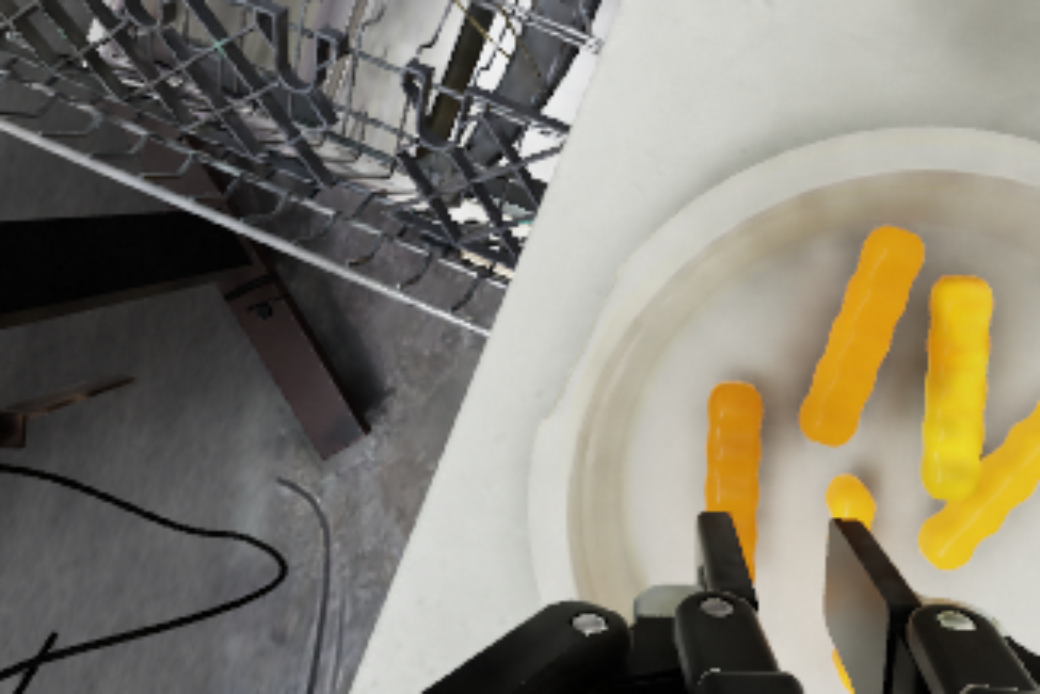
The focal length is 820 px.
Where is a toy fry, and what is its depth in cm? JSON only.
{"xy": [958, 378], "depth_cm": 19.2}
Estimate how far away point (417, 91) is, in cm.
35.5
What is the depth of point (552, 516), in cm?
19.4
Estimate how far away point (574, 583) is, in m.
0.20
